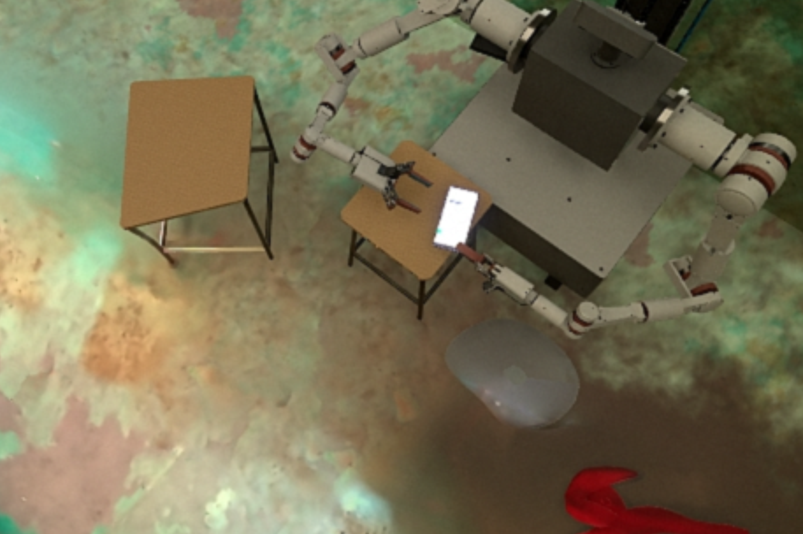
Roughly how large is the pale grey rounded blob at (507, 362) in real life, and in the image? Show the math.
True size ≈ 33.0 cm
Endpoints: (472, 327), (561, 416)
Size in the image = √((561 - 472)² + (416 - 327)²) = 126 px
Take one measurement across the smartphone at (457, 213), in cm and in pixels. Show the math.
True size ≈ 16.8 cm
Endpoints: (446, 251), (465, 188)
Size in the image = √((465 - 446)² + (251 - 188)²) = 66 px
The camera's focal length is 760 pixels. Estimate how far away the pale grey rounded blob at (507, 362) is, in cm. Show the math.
Distance = focal length · true size / size in the image = 760 · 33.0 / 126 = 199.0 cm
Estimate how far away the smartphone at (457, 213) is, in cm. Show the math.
Distance = focal length · true size / size in the image = 760 · 16.8 / 66 = 193.5 cm
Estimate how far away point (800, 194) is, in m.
2.308
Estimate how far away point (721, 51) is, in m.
2.514
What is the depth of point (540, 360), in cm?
210.9
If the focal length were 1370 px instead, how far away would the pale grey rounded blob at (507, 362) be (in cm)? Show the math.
Distance = focal length · true size / size in the image = 1370 · 33.0 / 126 = 358.8 cm
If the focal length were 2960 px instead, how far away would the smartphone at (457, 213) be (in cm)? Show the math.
Distance = focal length · true size / size in the image = 2960 · 16.8 / 66 = 753.5 cm
